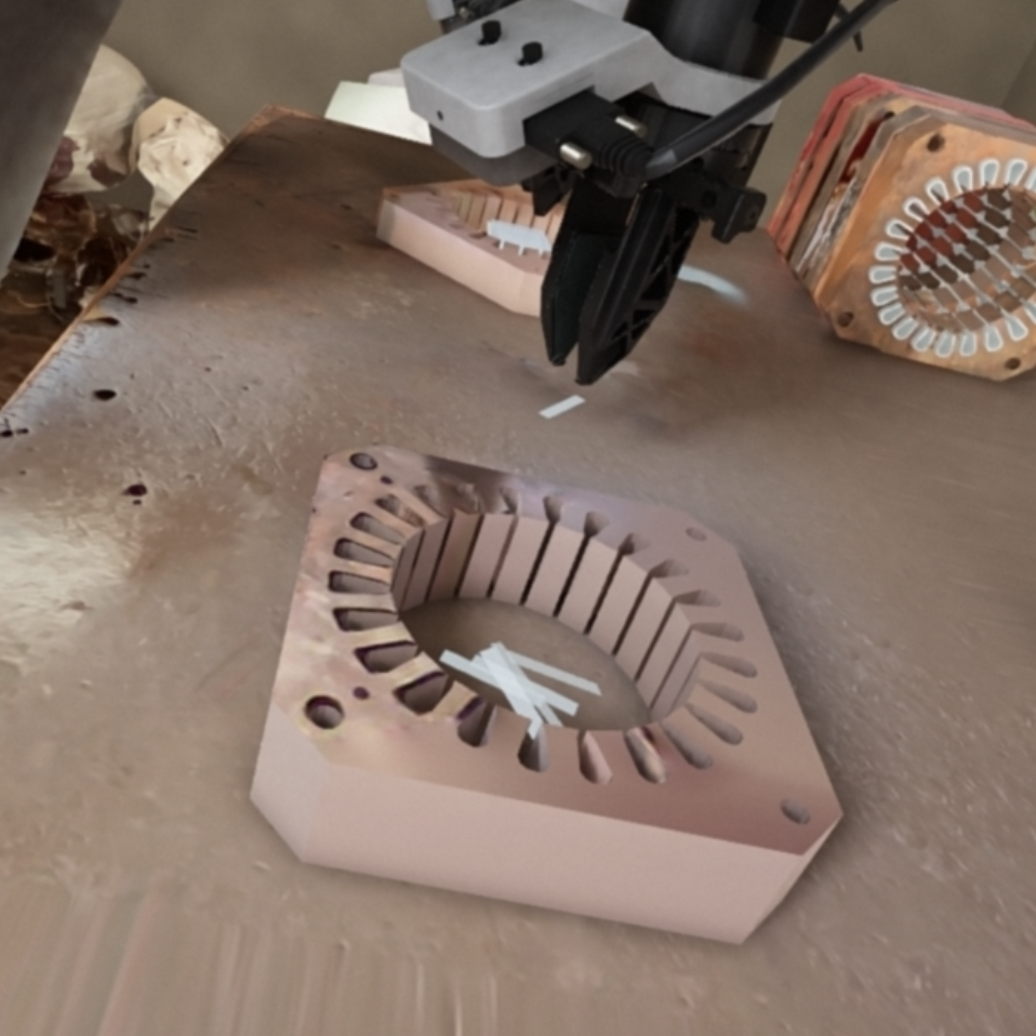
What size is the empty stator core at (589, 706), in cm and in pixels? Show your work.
Physical size ~ 12.9 cm
Edges: (283, 640), (819, 756)
Apparent size = sqrt((819 - 283)**2 + (756 - 640)**2) = 548 px
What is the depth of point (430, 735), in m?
0.212
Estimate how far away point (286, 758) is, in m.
0.212
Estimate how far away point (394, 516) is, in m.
0.278
